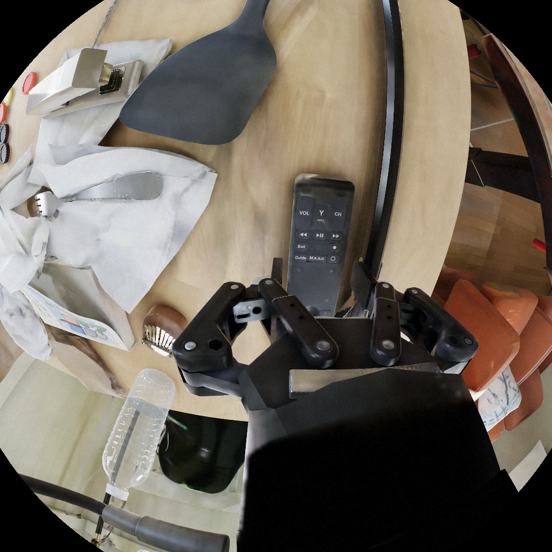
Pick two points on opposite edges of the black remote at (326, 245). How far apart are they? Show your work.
Physical size ≈ 4.5 cm
Edge pixels: (290, 242), (347, 248)
Size in the image = sqrt((347 - 290)^2 + (248 - 242)^2) = 57 px
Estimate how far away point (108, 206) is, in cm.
15.8
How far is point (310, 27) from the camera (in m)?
0.095
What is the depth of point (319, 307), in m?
0.190
